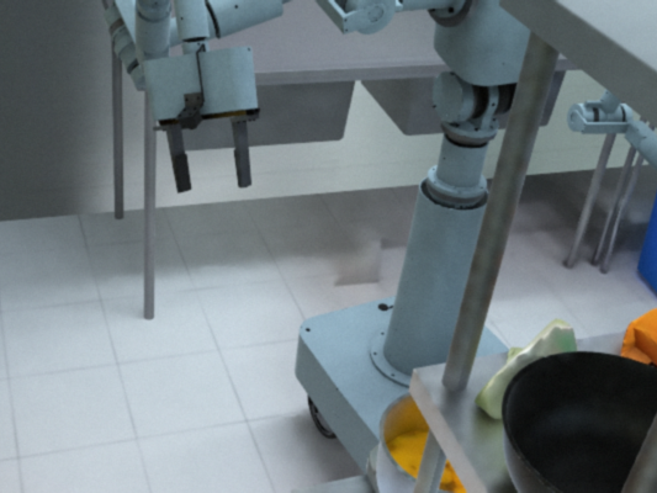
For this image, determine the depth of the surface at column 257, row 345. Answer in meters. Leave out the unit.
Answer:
2.92
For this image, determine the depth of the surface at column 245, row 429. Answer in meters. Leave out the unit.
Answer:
2.62
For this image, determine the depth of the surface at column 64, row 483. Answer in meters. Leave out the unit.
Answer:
2.39
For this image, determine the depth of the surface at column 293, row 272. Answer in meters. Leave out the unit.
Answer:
3.26
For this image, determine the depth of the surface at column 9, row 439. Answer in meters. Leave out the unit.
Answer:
2.48
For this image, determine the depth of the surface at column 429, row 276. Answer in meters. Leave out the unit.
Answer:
2.18
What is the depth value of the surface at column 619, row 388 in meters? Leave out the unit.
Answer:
0.87
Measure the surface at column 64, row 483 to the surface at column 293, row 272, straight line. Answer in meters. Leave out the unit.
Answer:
1.16
